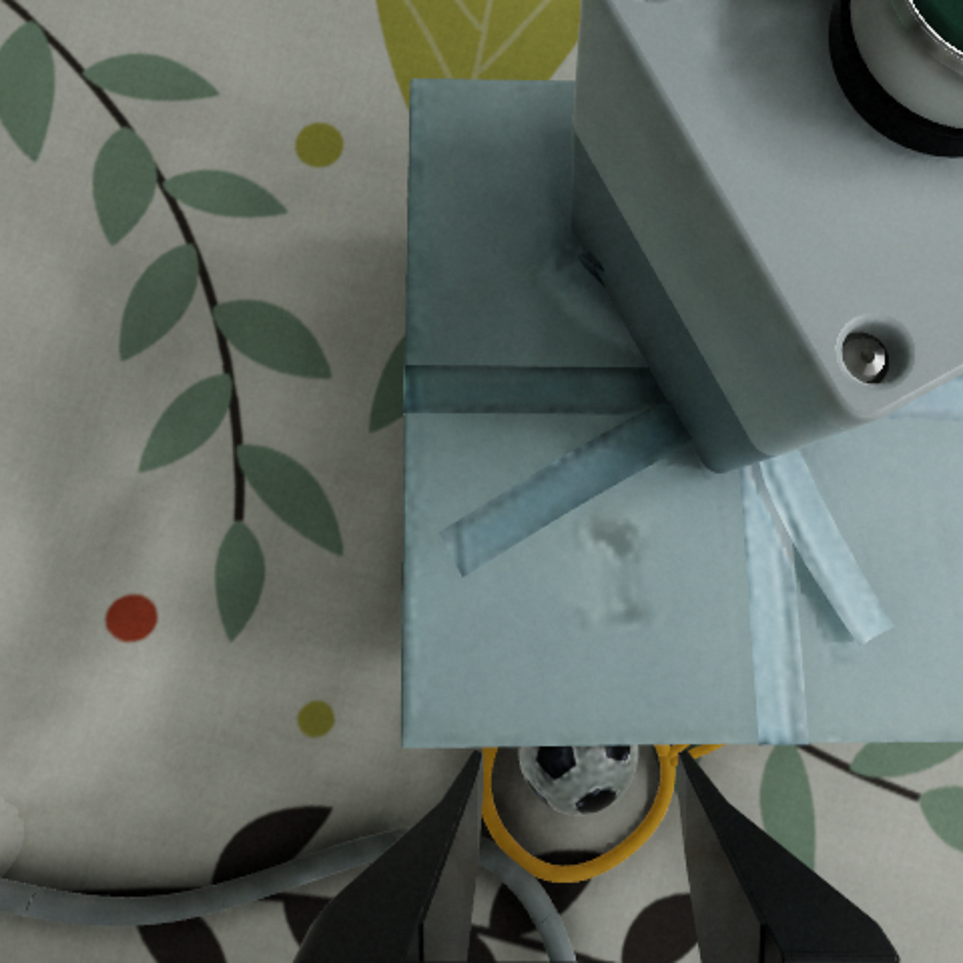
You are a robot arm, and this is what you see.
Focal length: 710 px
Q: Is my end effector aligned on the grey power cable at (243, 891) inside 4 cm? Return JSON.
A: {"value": false}
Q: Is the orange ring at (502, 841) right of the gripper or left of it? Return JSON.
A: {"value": "left"}
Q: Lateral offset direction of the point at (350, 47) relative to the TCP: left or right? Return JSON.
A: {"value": "left"}
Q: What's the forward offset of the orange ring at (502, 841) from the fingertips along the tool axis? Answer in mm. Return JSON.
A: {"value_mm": 10}
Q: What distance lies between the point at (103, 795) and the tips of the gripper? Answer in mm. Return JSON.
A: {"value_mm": 143}
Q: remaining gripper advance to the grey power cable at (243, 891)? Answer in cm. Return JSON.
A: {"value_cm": 0.6}
